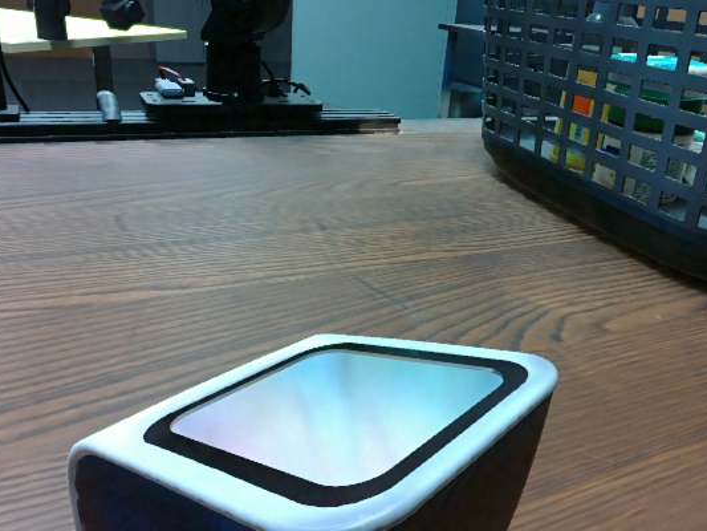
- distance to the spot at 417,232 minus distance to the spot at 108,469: 0.328 m
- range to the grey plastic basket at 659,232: 0.436 m
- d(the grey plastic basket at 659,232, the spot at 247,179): 0.349 m
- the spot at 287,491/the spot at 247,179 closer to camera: the spot at 287,491
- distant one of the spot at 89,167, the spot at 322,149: the spot at 322,149
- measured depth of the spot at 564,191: 0.532 m
